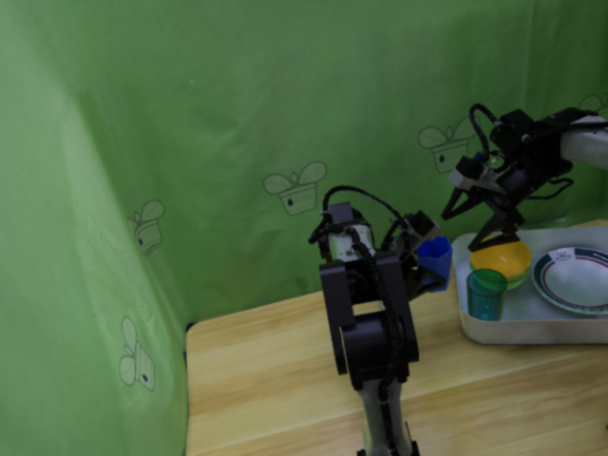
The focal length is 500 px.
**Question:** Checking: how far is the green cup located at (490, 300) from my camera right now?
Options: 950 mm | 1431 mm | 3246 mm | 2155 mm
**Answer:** 950 mm

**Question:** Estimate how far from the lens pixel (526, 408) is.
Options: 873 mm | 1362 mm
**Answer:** 873 mm

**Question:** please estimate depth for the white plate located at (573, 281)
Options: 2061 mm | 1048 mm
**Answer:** 1048 mm

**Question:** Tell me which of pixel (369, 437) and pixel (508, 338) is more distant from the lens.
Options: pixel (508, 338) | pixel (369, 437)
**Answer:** pixel (508, 338)

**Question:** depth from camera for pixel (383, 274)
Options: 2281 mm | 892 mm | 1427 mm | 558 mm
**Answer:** 558 mm

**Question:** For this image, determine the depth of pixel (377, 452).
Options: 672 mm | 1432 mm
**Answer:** 672 mm

